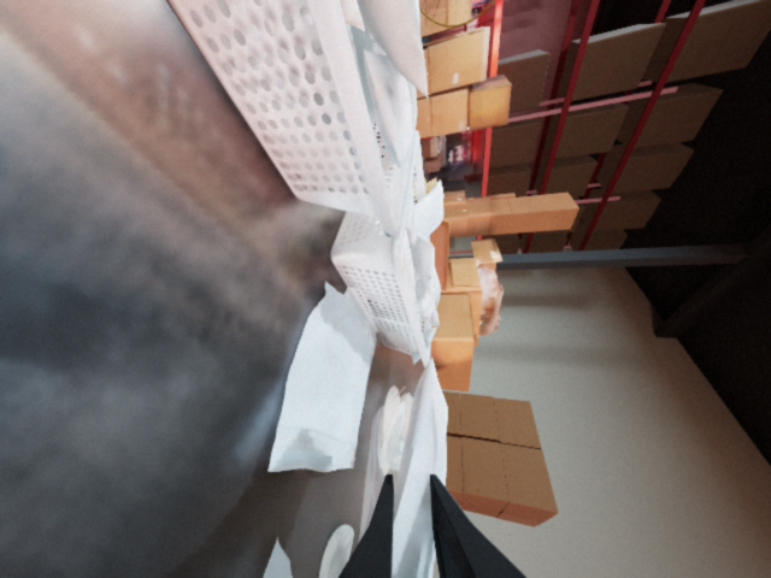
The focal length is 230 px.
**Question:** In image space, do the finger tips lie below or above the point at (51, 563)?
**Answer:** above

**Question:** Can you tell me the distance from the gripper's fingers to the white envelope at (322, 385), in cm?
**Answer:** 19.3 cm

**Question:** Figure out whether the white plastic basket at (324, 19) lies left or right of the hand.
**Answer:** left

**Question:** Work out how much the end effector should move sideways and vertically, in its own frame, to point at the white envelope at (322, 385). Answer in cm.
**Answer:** left: 8.8 cm, then down: 4.1 cm

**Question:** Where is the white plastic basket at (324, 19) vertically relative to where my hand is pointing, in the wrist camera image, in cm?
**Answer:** up: 21.8 cm

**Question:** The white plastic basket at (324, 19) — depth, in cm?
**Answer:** 11.0 cm

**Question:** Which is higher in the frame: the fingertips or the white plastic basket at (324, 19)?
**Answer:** the white plastic basket at (324, 19)

